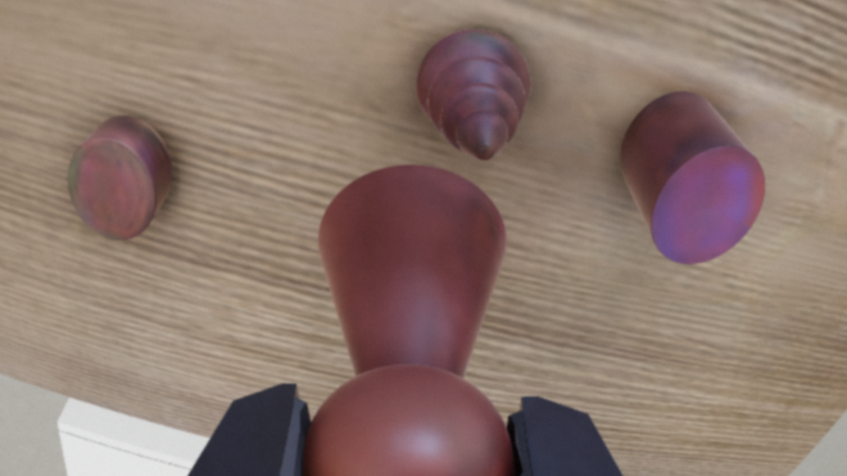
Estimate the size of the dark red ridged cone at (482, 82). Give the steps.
True span ≈ 3.4 cm
Opposite edges: (437, 128), (517, 48)
Apparent span = √((517 − 437)² + (128 − 48)²) = 113 px
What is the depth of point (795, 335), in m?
0.268
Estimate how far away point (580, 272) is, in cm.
24.8
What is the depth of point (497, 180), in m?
0.229
